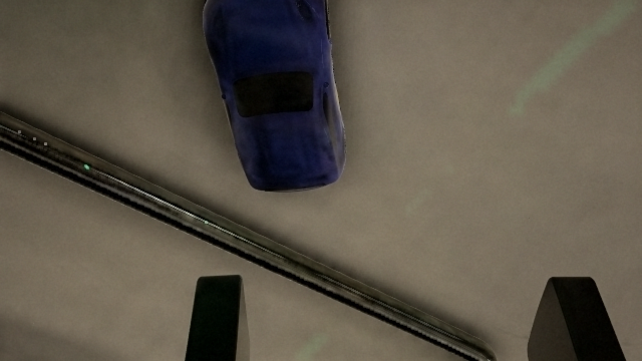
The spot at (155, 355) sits 12.4 inches from the camera.
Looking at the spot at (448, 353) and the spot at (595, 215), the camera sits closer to the spot at (595, 215).
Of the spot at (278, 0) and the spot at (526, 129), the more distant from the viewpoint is the spot at (526, 129).
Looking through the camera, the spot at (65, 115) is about 8.6 inches away.
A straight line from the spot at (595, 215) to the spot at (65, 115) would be 7.2 inches long.
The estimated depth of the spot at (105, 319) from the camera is 11.6 inches.
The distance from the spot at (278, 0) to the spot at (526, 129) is 3.7 inches.
